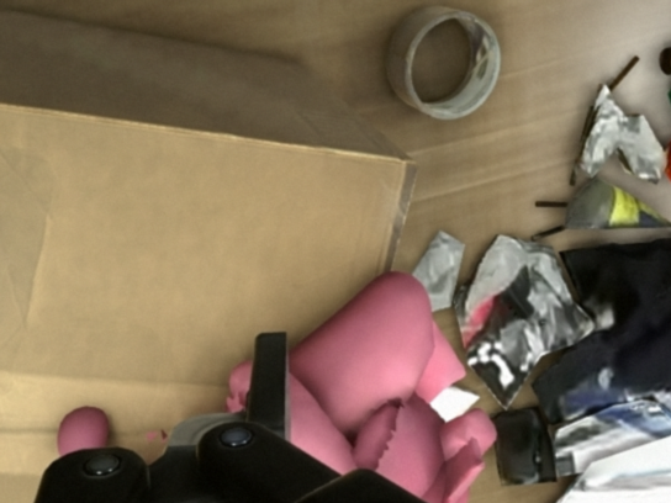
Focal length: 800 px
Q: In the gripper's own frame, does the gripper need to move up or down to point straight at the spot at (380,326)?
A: Go down.
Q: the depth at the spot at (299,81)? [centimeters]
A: Roughly 56.8 centimetres from the viewpoint.
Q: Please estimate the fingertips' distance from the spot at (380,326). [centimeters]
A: About 25.2 centimetres straight-line.
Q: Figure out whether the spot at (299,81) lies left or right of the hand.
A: The answer is left.
